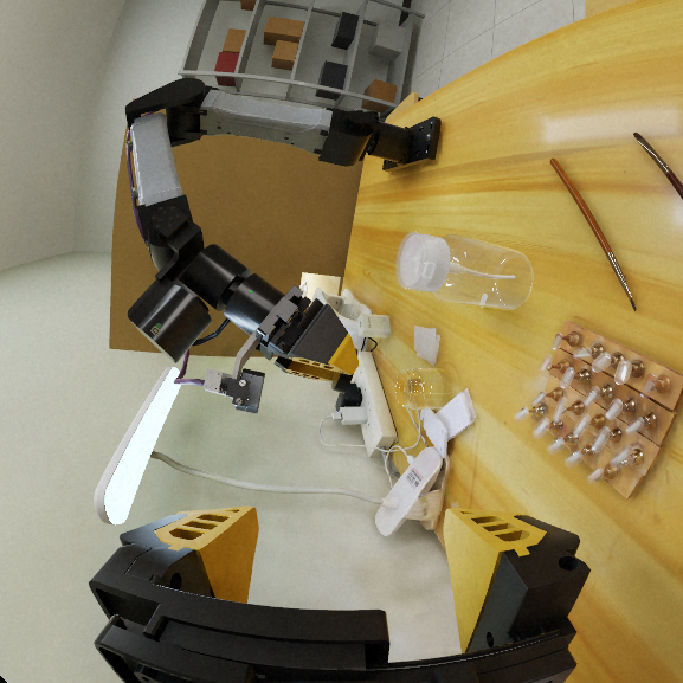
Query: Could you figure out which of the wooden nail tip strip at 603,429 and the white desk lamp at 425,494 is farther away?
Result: The white desk lamp.
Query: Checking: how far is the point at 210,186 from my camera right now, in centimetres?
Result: 72.1 centimetres.
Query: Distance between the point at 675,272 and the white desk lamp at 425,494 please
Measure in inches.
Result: 13.1 inches.
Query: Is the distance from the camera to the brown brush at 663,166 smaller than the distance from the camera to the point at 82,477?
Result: Yes.
